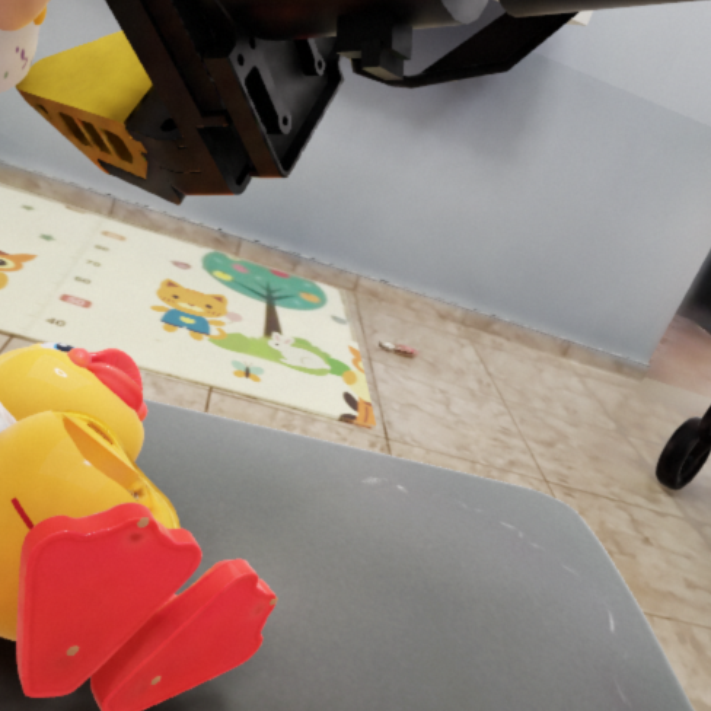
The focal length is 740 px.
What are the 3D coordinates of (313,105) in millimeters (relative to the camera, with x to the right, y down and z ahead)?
(-11, -65, 193)

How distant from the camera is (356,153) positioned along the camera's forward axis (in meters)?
2.063

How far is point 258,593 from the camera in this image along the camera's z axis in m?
0.277

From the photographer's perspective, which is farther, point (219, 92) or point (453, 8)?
point (219, 92)

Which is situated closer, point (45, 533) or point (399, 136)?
point (45, 533)

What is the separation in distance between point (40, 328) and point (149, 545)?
1258 mm

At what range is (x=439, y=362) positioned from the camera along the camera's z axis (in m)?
1.974

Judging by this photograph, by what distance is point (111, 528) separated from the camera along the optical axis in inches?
8.79

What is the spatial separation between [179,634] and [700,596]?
136.9 cm

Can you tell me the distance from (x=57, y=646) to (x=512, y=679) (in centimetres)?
23.8

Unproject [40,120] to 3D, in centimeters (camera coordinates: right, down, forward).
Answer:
(-82.8, -61.8, 194.9)

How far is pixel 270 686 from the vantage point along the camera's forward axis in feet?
1.058

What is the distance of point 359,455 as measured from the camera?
51.6 cm

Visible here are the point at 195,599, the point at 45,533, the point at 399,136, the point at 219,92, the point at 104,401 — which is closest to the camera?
the point at 219,92

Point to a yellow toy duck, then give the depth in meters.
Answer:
(72, 539), 0.217 meters

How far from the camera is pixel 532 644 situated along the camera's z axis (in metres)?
0.408

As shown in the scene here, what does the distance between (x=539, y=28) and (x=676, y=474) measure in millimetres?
1704

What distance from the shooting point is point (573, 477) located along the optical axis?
1.640 metres
